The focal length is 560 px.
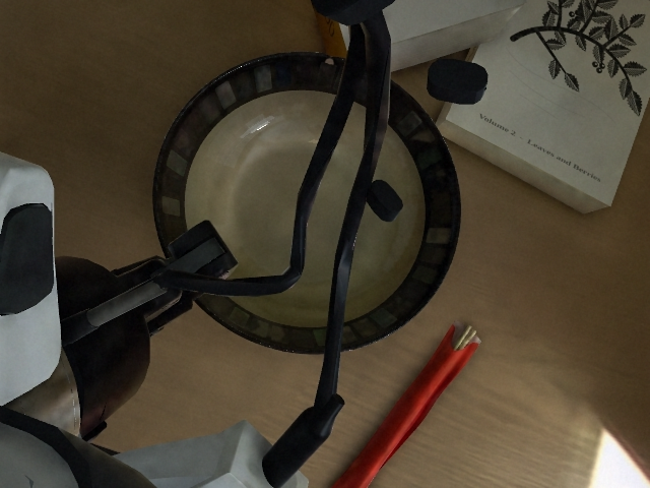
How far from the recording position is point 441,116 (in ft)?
1.517

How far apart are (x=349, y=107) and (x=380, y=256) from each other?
26.5 cm

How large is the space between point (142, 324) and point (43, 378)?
0.215 ft

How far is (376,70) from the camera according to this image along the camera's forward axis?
12.7 cm

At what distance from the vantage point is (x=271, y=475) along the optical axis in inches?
7.11

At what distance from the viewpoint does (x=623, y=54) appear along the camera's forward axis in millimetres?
481

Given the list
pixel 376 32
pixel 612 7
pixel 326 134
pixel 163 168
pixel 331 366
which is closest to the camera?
pixel 376 32

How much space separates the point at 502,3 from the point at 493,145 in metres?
0.106

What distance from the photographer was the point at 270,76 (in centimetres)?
37.5

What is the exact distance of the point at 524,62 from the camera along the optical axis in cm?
46.3

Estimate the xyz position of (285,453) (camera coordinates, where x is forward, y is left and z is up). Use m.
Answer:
(0.179, 0.013, -0.068)

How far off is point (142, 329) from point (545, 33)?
1.360 feet

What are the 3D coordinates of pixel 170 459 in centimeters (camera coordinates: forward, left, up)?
(18.7, 5.2, -7.2)

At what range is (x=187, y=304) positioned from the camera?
0.300 m

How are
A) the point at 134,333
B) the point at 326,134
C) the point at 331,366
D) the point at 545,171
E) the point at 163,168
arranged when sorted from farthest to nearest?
the point at 545,171, the point at 163,168, the point at 134,333, the point at 331,366, the point at 326,134

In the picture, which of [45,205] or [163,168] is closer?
[45,205]

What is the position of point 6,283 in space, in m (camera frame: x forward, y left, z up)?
(0.159, 0.091, -0.011)

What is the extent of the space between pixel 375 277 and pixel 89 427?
9.09 inches

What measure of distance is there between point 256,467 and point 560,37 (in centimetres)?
44.3

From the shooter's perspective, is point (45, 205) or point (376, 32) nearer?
point (376, 32)

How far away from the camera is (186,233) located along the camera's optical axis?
0.869ft

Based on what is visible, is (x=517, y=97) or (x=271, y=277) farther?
(x=517, y=97)

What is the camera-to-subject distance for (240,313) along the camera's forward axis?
355mm
